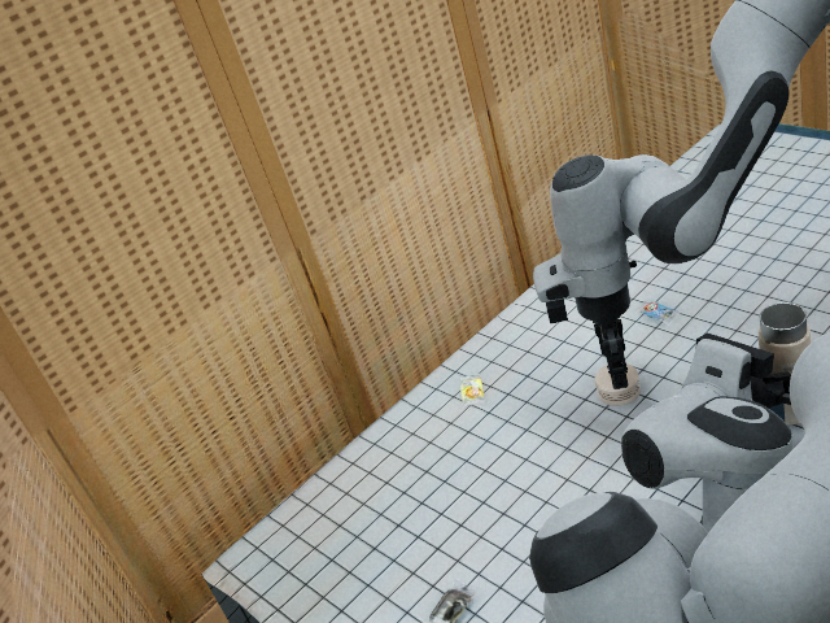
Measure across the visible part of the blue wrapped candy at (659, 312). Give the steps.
True size ≈ 6.2 cm
Opposite edges: (640, 305), (674, 318)
Size in pixels = √((674 − 640)² + (318 − 305)²) = 36 px
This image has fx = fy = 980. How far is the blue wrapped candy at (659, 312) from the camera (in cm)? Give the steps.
Depth = focal length × true size / size in pixels = 980 × 6.2 / 36 = 168.8 cm
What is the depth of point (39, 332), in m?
1.439
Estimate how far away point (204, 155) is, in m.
1.535
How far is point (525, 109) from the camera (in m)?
2.024
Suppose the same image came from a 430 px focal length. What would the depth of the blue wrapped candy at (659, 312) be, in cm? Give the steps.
Depth = focal length × true size / size in pixels = 430 × 6.2 / 36 = 74.1 cm
